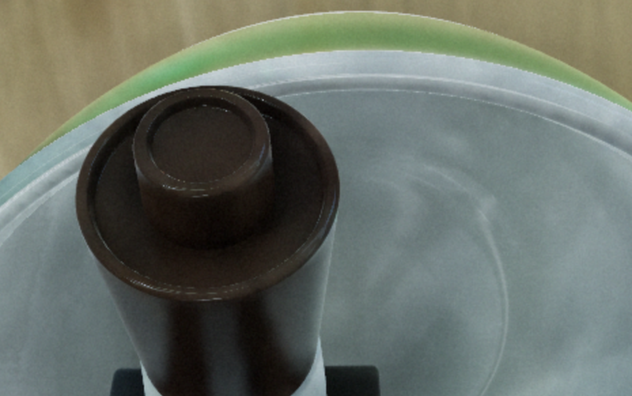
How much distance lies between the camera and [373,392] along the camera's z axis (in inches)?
4.77

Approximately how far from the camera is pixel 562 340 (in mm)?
214

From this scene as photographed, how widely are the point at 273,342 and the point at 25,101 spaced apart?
5.26 inches

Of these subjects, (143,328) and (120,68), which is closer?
(143,328)

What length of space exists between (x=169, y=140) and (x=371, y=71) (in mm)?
41

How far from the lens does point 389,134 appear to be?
0.675 feet

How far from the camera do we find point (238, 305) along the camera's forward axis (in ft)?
0.275

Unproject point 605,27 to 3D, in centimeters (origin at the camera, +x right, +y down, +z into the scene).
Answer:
(4.9, -2.9, 20.9)

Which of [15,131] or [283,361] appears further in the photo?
[15,131]

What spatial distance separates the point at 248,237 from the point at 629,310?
0.132 metres

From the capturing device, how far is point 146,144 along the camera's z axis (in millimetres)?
83

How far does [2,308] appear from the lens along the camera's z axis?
181 mm

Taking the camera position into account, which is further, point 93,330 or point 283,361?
point 93,330

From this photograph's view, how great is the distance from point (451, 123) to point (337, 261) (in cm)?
3.2

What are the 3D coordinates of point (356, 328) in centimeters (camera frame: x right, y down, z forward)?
(0.7, 2.3, 21.6)

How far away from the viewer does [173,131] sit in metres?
0.085

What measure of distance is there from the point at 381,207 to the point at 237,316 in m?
0.127

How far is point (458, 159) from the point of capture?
0.678 ft

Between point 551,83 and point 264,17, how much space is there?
0.095m

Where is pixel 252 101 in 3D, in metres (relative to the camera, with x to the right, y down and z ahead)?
(-0.005, -0.007, 0.093)

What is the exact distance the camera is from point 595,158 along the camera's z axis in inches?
7.54
